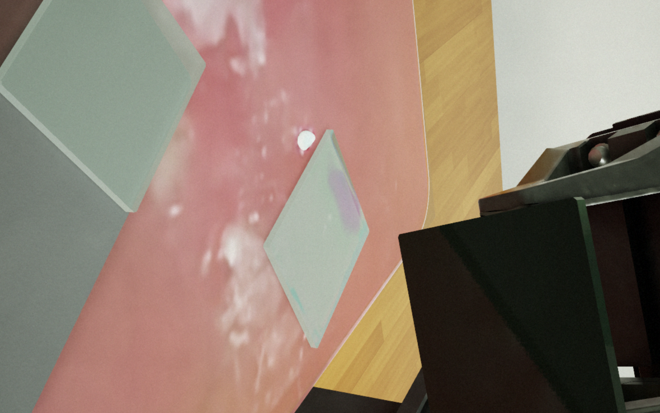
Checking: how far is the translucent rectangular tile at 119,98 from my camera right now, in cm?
I'd say 18.9 cm.

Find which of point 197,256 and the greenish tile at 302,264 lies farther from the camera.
That's the greenish tile at 302,264.

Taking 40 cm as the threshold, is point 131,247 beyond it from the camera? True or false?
false

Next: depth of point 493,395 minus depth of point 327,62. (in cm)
My estimate is -16.6 cm.

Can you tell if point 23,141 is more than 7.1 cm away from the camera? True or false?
true

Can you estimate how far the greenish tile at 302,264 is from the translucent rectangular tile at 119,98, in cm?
15.3 cm

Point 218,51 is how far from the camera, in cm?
26.9 cm.

